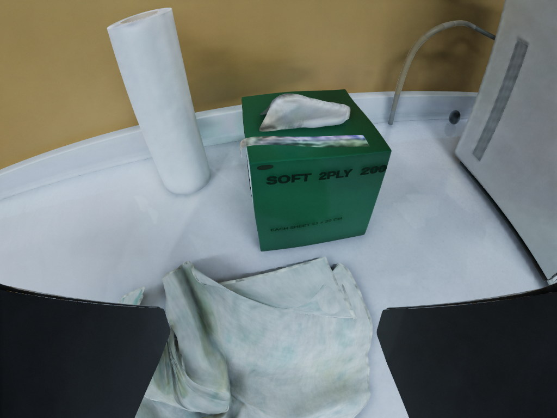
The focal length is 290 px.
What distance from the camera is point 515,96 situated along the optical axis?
24.3 centimetres

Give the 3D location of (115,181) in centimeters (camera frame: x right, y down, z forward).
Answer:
(-23.7, -4.0, 37.3)

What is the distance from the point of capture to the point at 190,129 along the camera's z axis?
29.5 centimetres

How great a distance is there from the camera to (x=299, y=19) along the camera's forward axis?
329 millimetres

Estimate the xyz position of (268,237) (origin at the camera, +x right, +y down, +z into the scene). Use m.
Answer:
(-0.009, 0.028, 0.279)

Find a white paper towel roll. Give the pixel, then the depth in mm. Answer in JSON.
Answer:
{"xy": [144, 53], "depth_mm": 210}

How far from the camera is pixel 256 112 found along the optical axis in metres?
0.256

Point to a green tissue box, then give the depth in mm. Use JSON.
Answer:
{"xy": [320, 192], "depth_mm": 244}

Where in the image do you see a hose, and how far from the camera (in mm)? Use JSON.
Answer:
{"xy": [399, 83], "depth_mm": 378}

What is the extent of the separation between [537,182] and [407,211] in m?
0.173

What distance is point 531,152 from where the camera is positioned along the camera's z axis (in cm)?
24.1

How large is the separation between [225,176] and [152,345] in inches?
12.24

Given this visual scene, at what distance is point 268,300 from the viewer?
0.773ft

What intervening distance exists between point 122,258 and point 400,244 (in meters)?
0.311

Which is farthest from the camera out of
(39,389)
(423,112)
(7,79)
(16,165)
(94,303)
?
(423,112)

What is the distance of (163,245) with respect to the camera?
302 millimetres

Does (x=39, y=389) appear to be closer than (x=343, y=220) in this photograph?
Yes

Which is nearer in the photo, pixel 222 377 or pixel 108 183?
pixel 222 377

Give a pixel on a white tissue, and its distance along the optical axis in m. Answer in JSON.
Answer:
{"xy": [298, 106], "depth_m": 0.219}

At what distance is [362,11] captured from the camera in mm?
331

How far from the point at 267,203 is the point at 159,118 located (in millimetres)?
141
